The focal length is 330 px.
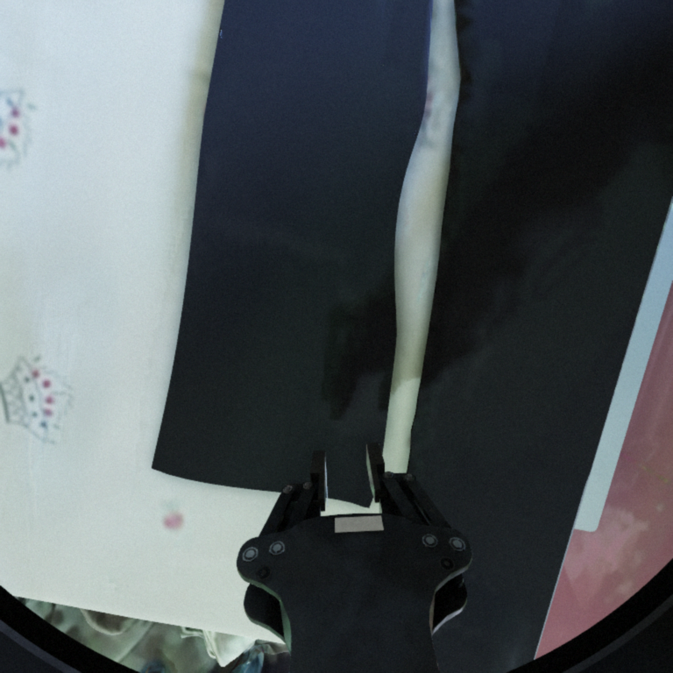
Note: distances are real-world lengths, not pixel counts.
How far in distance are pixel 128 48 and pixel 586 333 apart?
352 millimetres

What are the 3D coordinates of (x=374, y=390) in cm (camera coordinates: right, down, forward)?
(2.6, 3.7, 22.4)

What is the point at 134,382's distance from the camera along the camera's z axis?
0.227 meters

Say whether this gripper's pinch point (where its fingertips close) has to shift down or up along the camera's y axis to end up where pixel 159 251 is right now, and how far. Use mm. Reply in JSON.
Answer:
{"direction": "up", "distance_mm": 130}

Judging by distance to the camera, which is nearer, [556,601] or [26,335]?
[26,335]

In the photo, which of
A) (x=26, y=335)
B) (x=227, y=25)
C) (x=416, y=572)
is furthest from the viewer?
(x=26, y=335)

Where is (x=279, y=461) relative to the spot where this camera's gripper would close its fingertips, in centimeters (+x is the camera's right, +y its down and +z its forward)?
(-4.5, 1.5, 3.2)

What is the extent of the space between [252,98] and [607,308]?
269 mm

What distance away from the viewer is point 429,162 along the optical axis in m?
0.220

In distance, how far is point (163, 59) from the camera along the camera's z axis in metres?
0.208

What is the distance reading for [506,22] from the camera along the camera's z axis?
8.04 inches

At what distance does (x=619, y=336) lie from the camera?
22.2cm

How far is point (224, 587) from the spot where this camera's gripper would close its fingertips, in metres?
0.149

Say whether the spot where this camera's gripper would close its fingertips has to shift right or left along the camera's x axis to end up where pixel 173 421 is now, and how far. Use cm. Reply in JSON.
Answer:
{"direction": "left", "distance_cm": 11.7}

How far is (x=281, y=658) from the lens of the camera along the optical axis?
0.446 meters

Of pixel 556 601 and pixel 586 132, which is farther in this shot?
pixel 556 601

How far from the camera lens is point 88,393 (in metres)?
0.227

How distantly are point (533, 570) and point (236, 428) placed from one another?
0.241 meters

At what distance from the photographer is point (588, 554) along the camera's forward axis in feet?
3.606

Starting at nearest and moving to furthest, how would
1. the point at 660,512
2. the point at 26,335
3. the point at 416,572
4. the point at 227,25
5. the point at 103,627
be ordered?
the point at 416,572 → the point at 227,25 → the point at 26,335 → the point at 103,627 → the point at 660,512

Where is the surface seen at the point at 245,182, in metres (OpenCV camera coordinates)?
(-0.058, -0.098, 0.209)

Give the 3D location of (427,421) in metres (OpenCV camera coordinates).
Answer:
(0.063, 0.060, 0.228)

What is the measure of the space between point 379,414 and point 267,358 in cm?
8.6

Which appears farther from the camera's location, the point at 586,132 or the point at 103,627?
the point at 103,627

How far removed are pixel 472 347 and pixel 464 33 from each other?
0.652 ft

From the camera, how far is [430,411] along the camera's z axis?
0.745 ft
